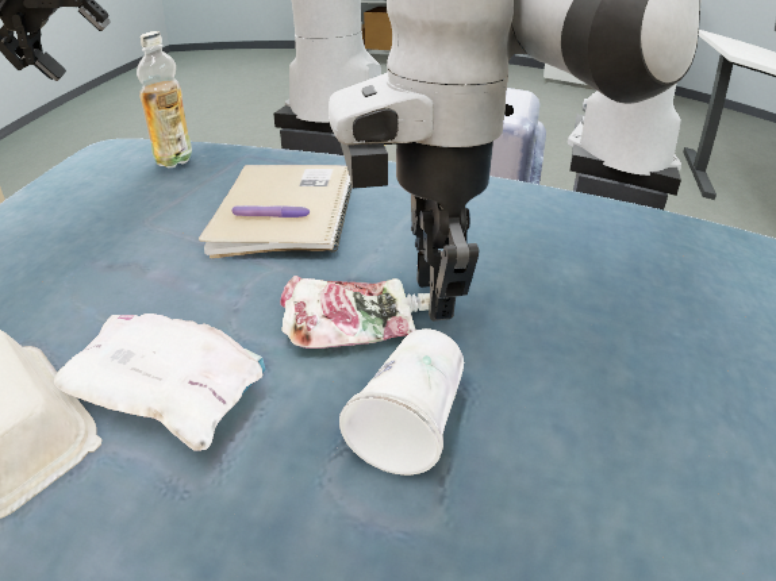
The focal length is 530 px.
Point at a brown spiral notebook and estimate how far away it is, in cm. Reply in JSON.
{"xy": [283, 185], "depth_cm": 67.6}
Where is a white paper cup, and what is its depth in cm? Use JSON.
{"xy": [369, 424], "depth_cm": 38.8}
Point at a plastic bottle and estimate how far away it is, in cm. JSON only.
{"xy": [161, 106], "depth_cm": 70.0}
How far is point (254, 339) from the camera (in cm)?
47.9
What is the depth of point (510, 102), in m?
0.888
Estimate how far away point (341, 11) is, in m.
0.735
